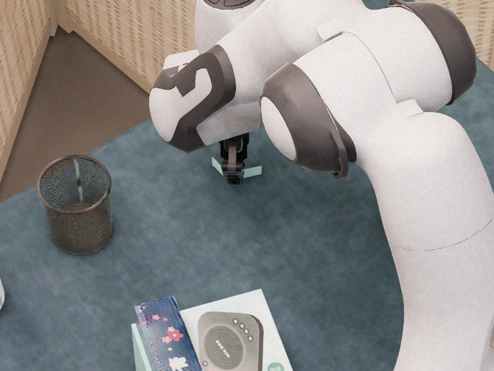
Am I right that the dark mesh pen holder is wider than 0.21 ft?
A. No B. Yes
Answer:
B.
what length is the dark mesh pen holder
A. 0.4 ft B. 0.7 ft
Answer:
A.
